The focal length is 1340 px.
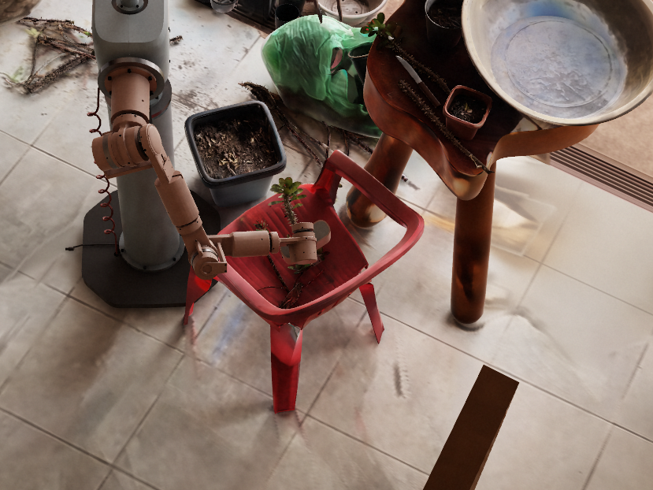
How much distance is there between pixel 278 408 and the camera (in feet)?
13.572

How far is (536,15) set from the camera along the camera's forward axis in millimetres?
3986

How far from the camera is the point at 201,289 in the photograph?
397.6 centimetres

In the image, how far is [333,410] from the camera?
4.164 meters

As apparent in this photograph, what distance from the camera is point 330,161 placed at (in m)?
3.954

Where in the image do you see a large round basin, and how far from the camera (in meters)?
(580, 10), 3.976 meters

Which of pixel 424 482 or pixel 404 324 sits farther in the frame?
pixel 404 324

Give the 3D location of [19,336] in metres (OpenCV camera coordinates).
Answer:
(-0.964, 0.288, 4.241)

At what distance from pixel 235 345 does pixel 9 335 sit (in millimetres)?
708

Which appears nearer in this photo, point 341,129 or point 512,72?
point 512,72

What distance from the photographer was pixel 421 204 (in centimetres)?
457.9

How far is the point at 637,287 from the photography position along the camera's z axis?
4458 millimetres

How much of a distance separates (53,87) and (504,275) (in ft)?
5.607

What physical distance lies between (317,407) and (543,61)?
126.5 cm

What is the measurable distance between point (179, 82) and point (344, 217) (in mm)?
802

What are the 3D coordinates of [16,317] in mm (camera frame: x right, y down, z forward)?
(-979, 231, 4276)

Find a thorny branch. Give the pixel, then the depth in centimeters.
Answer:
(287, 193), 392.6 centimeters

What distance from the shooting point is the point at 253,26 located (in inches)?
195.53
